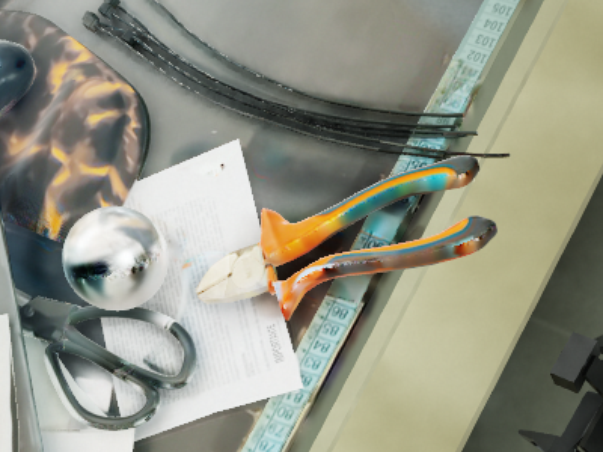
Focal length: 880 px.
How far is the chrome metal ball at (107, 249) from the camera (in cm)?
46.1
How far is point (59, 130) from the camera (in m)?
0.52
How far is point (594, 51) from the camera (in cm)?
152.2
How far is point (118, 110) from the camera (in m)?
0.52
